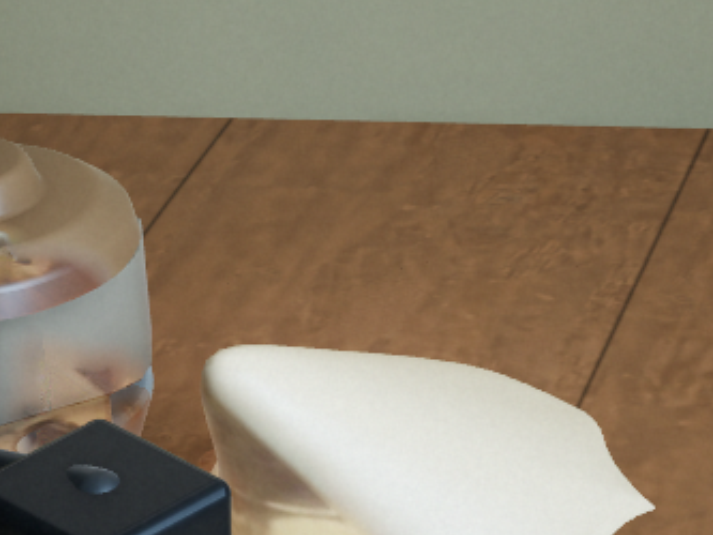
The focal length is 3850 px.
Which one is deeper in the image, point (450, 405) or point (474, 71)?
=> point (474, 71)
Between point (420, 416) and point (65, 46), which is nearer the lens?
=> point (420, 416)
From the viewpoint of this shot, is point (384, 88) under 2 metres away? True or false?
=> True.
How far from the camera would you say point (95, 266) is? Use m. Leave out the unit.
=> 1.20
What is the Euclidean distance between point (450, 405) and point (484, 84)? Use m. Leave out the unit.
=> 0.38
